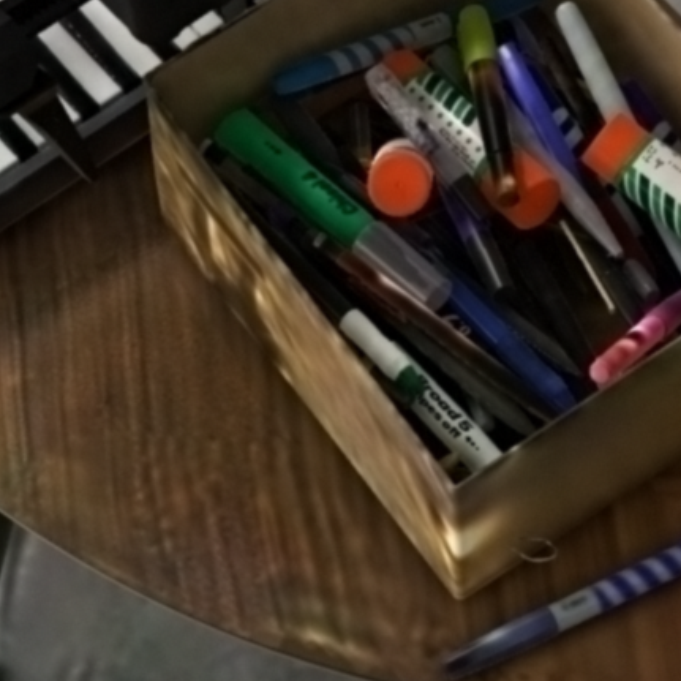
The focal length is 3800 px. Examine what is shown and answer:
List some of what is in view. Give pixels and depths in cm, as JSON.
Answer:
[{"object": "blue striped marker", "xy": [316, 68], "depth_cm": 162.2}]

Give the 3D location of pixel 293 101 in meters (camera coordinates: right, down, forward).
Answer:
(-0.020, -0.102, 1.624)

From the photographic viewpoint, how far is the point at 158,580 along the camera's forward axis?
1569 millimetres

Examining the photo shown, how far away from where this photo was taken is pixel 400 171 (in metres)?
1.546

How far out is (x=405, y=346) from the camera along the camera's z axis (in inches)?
62.54

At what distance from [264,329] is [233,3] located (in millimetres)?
143

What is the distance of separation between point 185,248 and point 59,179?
0.062 m

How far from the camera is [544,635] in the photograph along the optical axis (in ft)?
5.045

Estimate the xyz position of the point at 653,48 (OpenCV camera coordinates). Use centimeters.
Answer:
(13.1, -12.3, 159.6)

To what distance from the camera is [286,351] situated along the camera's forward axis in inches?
62.51

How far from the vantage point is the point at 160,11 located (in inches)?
59.42

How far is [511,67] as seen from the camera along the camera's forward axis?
1606mm

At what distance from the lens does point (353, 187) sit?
62.56 inches
